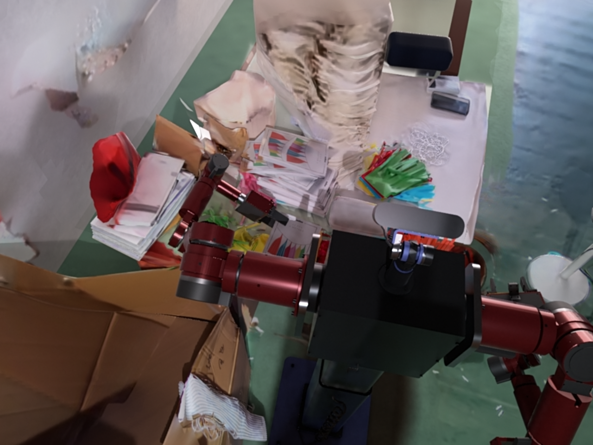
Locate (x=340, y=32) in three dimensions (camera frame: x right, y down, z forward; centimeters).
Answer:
(19.6, -85.2, 213.3)

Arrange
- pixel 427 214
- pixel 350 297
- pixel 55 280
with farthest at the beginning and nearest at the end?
pixel 55 280 > pixel 350 297 > pixel 427 214

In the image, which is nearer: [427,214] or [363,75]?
[427,214]

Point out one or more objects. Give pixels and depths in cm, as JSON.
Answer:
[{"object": "flat box", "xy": [272, 146], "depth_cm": 170.7}, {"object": "small white box", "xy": [443, 86], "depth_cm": 210.8}, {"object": "black rounded block", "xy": [438, 57], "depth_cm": 210.7}, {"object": "red bag", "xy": [103, 185], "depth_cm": 152.8}]

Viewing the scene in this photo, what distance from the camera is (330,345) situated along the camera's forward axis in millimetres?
1084

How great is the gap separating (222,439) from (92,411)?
0.446 meters

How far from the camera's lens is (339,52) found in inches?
81.35

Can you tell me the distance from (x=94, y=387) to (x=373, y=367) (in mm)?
1021

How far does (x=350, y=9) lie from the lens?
2210 millimetres

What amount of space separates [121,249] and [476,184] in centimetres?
133.7

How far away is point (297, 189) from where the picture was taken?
167.7 centimetres

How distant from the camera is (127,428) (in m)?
1.568

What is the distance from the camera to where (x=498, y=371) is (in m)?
1.253

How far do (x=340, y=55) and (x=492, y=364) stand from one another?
138.8 cm

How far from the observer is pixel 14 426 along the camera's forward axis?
1547 mm

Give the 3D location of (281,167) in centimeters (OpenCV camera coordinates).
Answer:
(-5.4, -19.5, 169.5)

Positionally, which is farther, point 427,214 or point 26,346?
point 26,346

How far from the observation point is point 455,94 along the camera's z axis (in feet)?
6.939
